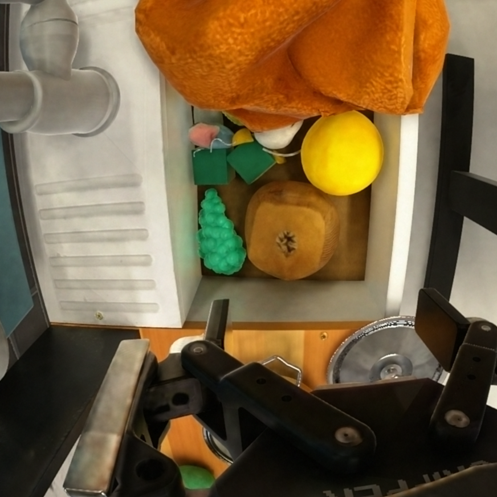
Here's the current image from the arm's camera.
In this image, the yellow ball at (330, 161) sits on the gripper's right.
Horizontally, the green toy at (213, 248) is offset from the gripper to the left.
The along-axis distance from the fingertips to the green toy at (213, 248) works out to 14.7 cm.
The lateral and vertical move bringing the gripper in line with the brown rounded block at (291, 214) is 0.4 cm left and 1.8 cm up.
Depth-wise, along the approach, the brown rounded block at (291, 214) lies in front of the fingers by 10.7 cm.
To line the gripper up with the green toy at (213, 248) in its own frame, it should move 6.6 cm left and 1.9 cm down.
